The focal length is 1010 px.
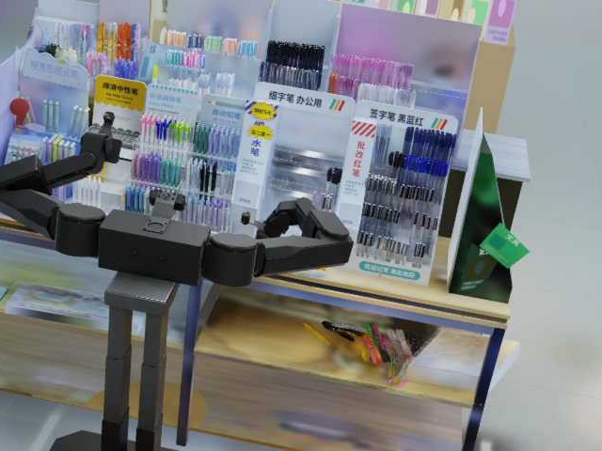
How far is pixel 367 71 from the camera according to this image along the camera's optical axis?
3164mm

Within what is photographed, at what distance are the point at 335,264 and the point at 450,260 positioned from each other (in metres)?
0.593

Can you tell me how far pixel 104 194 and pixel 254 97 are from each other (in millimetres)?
569

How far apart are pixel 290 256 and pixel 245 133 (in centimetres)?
65.7

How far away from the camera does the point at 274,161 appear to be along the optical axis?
10.543ft

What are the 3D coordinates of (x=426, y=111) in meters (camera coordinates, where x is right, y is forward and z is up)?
(0.387, 3.108, 0.352)

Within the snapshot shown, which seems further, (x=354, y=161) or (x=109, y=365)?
(x=354, y=161)

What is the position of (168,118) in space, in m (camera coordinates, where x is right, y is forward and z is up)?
(-0.419, 3.185, 0.339)

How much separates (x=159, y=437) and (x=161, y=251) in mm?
560

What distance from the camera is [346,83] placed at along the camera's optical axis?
314.9cm

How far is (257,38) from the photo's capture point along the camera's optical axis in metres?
3.254

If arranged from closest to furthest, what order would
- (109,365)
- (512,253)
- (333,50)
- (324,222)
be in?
1. (109,365)
2. (324,222)
3. (512,253)
4. (333,50)

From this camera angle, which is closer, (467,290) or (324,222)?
(324,222)

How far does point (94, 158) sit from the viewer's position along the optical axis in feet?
9.032

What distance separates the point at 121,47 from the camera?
325.1cm

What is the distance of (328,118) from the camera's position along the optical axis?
316.9 cm

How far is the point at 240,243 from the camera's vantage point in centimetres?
249.8
